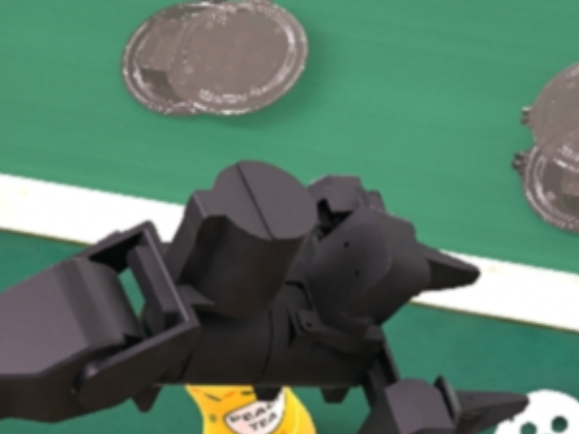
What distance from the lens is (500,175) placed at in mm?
3426

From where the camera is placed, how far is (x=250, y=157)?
3469 millimetres

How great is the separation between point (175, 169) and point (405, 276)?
59.2 centimetres

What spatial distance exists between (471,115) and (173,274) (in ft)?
2.024

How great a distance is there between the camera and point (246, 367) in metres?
2.914

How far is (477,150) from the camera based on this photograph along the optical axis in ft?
11.287

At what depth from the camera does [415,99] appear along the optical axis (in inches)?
136.69

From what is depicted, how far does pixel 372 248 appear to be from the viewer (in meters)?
2.904

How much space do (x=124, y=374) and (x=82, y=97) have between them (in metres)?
0.676

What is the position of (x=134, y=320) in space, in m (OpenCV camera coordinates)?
(-0.081, 0.054, 2.877)

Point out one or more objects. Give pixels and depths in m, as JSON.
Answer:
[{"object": "grey-brown metallic component", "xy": [212, 55], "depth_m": 3.486}]

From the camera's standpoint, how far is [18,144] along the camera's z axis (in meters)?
3.508

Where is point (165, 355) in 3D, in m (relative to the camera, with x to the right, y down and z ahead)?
(-0.064, 0.072, 2.866)

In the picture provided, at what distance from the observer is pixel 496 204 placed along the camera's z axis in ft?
11.199

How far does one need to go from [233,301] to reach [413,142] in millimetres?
598
